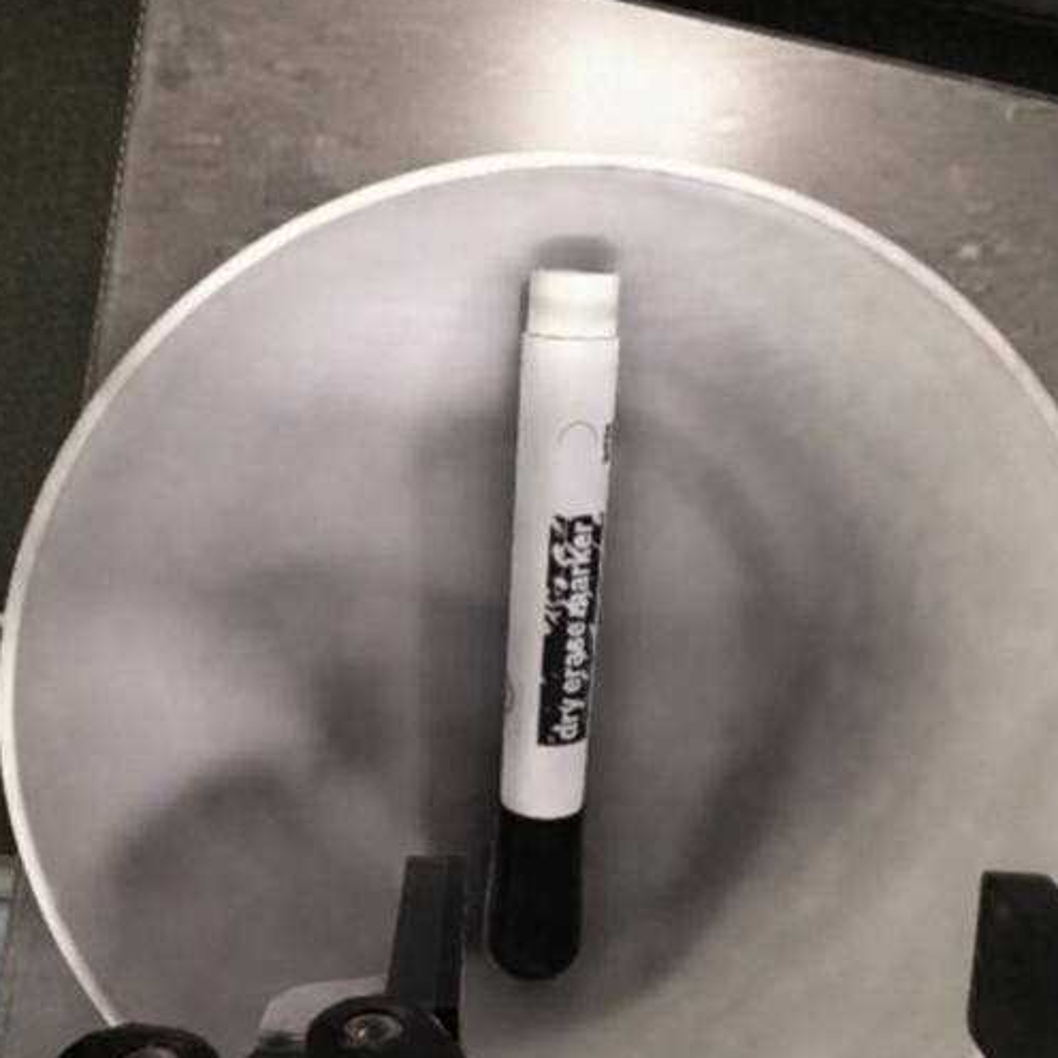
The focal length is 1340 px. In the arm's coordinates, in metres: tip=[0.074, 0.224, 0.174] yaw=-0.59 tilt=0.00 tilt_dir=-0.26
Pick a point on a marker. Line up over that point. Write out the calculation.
Marker: at (549, 747)
Going straight down, the gripper lands at: (633, 696)
Offset right in the picture ≈ -0.017 m
Offset up in the picture ≈ -0.003 m
Picture right, in the arm's axes = (cos(yaw), sin(yaw)) = (cos(-0.59), sin(-0.59)) = (0.831, -0.556)
Picture up, in the arm's axes = (-sin(yaw), cos(yaw)) = (0.556, 0.831)
Move = offset right × picture right + offset up × picture up = -0.017 × (0.831, -0.556) + (-0.003) × (0.556, 0.831) = (-0.016, 0.007) m
Goal = tip + move = (0.074, 0.224) + (-0.016, 0.007) = (0.058, 0.231) m
Distance to move = √((-0.016)² + 0.007²) = 0.017 m
Lined up before moving (within 0.02 m)? 0.017 < 0.02, so yes
